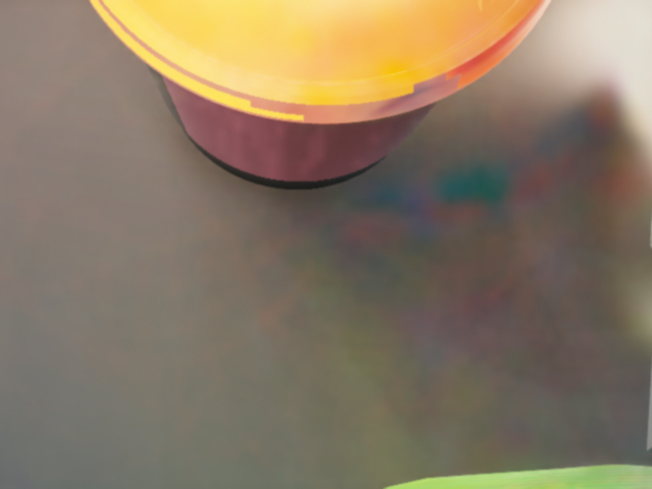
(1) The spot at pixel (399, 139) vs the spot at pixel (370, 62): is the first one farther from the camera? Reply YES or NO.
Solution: YES
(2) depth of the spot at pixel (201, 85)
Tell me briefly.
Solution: Approximately 0.257 m.
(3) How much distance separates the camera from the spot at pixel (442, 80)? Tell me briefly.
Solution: Looks like 0.256 m.
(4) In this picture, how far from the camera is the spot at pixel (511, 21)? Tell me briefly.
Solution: 0.258 m from the camera.
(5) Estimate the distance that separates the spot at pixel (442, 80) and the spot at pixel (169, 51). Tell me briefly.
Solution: Somewhere around 0.044 m.
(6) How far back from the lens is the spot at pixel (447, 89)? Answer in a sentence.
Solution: It's 0.261 m away.
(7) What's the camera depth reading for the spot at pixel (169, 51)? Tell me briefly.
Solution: Roughly 0.253 m.
